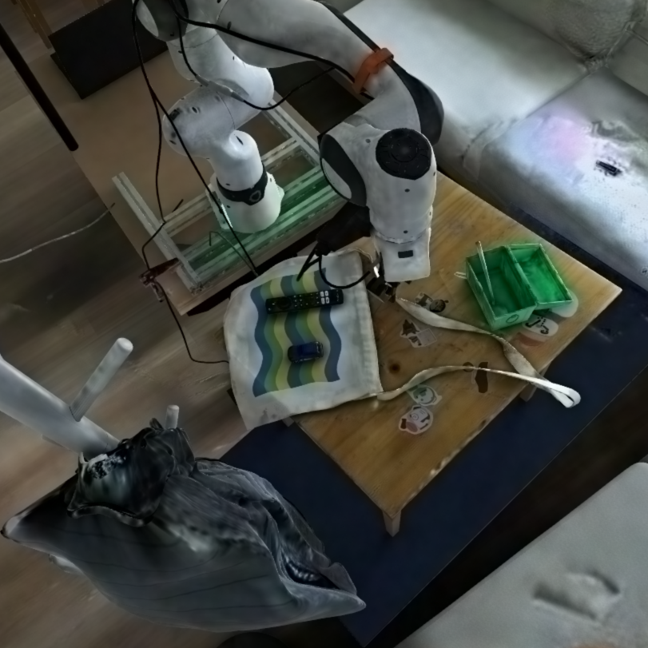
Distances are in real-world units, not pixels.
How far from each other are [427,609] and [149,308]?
4.904ft

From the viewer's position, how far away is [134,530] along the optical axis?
24.21 inches

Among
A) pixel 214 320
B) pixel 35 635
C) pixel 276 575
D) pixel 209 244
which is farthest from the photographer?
pixel 214 320

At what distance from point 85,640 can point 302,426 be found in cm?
130.8

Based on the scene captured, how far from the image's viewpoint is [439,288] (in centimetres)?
121.7

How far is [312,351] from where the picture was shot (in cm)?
115.2

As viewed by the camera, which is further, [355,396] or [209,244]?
[209,244]

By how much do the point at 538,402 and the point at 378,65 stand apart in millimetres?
1061

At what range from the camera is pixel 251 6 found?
2.722 feet

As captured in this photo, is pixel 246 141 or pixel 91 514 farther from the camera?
pixel 246 141

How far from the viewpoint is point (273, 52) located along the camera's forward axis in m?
0.861

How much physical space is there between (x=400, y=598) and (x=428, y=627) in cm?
8.5

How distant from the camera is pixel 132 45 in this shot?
6.234 feet

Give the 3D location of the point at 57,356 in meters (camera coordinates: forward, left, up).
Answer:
(2.373, 1.066, -0.130)

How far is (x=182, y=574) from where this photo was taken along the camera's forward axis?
2.231ft

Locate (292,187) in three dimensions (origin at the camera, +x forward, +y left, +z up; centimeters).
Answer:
(161.8, 8.4, 35.5)

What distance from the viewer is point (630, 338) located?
1.686 metres
